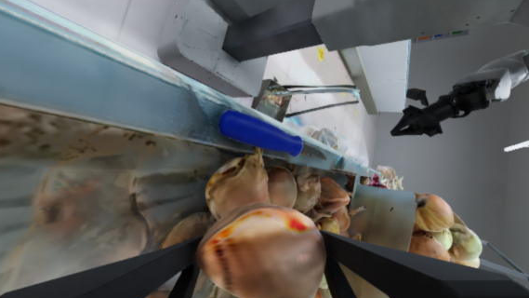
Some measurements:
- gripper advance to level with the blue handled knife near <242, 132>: 4.8 centimetres
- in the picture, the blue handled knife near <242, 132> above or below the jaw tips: above
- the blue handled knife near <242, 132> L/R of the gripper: left
